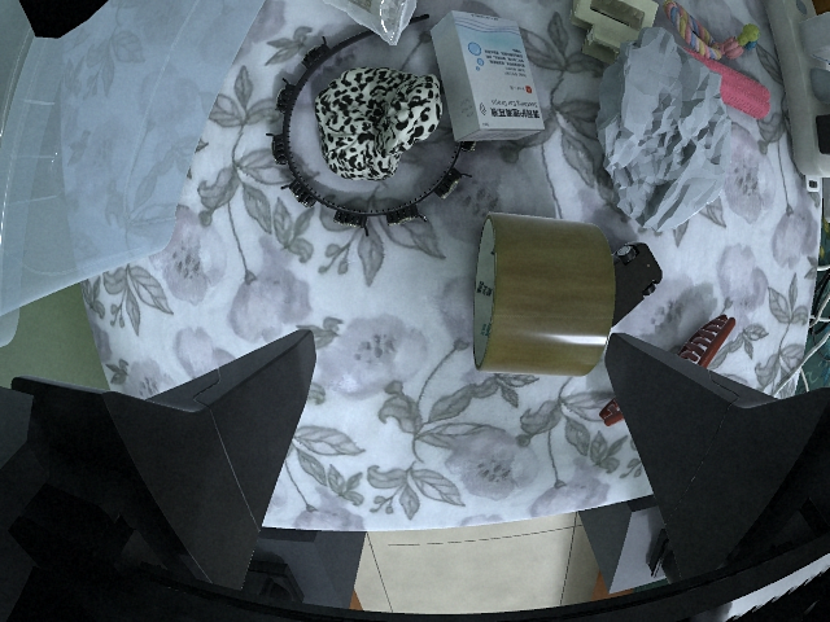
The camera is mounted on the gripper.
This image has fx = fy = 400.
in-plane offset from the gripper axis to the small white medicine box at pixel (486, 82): 2 cm to the right, 9 cm up
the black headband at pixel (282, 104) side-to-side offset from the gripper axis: 10 cm to the left
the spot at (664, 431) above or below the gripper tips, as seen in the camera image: below
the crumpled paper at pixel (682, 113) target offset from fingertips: 13 cm to the right, 9 cm up, 10 cm forward
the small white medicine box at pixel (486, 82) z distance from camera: 18 cm
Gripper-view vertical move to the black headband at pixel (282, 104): up
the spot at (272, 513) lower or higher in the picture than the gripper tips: lower
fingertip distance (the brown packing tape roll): 8 cm
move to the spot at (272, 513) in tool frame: 15 cm to the left, 24 cm down, 11 cm forward
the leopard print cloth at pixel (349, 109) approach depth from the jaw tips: 13 cm
